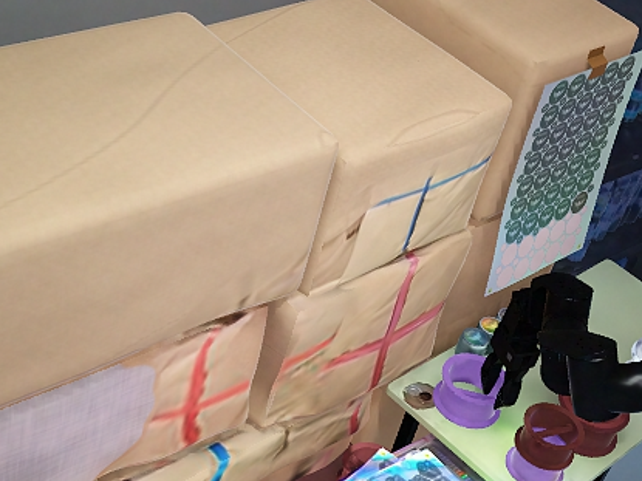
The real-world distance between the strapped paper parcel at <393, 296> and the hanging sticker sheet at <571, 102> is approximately 0.48 m.
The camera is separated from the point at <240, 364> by 2.13 m.
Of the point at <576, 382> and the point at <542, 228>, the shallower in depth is the point at <576, 382>.
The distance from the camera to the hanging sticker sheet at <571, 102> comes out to 2.30 m.
